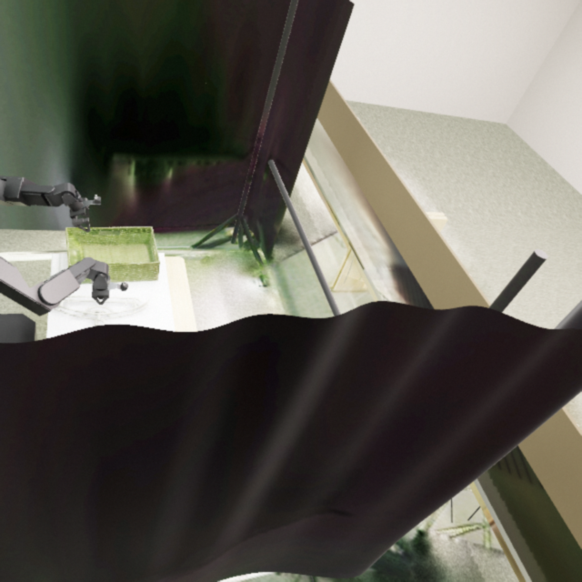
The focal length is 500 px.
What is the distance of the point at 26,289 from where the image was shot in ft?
5.487

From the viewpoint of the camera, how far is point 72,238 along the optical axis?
2337 millimetres

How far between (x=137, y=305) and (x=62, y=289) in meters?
0.480

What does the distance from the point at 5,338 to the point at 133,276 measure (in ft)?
2.306

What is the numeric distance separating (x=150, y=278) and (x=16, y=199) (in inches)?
25.08

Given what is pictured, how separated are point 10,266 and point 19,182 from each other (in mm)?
587

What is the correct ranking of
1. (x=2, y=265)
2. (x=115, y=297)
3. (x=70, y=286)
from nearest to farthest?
1. (x=2, y=265)
2. (x=70, y=286)
3. (x=115, y=297)

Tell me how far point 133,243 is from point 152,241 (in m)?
0.115

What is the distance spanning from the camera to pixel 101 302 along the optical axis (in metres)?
2.107

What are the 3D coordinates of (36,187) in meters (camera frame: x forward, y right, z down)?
(2.049, -1.037, -0.421)

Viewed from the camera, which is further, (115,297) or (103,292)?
(115,297)

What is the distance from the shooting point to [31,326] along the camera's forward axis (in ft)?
8.115

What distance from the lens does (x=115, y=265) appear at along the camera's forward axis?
7.296 feet

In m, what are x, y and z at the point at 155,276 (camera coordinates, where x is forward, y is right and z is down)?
(2.357, -0.634, -0.066)

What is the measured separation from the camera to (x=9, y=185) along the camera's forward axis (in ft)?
6.801

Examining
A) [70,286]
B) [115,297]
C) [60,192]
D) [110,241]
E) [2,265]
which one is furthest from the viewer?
[110,241]

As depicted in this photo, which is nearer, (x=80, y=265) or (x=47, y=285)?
(x=47, y=285)

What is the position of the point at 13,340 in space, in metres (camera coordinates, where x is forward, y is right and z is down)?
(2.394, -1.325, 0.236)

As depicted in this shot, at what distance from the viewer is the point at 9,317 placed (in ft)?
8.123

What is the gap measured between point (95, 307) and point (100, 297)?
55mm

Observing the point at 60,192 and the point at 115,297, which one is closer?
the point at 60,192

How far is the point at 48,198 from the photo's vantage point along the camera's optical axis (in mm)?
2035

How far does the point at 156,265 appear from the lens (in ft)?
7.561
